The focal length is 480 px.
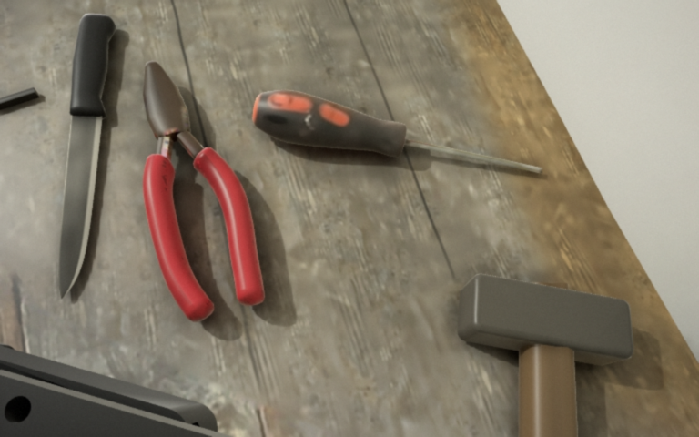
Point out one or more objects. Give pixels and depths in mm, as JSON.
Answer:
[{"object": "red pliers", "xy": [157, 86], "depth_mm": 331}, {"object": "hammer", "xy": [549, 313], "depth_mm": 281}, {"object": "thin dark bar", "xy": [32, 93], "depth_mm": 338}, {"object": "knife", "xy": [83, 115], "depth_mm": 331}]

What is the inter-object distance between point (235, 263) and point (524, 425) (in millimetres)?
188

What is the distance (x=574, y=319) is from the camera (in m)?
0.281

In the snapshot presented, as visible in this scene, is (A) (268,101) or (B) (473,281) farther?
(A) (268,101)

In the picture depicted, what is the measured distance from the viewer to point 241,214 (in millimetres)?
297

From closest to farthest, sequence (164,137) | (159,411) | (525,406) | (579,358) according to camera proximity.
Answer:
(159,411)
(525,406)
(579,358)
(164,137)

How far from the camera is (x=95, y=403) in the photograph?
7.7 cm

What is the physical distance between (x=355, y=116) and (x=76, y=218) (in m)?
0.191

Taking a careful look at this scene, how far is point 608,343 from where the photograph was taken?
277 millimetres

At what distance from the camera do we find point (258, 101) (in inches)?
12.81

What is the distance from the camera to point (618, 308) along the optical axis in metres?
0.286

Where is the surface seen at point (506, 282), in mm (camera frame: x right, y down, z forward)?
(93, 38, 287)

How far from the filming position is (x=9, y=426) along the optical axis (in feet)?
0.248

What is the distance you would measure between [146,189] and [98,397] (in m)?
0.233

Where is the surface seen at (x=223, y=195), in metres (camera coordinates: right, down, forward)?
(-0.079, -0.014, 0.302)

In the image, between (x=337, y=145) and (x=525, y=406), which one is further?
(x=337, y=145)

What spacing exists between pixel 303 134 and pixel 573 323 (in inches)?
8.07

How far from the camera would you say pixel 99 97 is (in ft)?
1.105
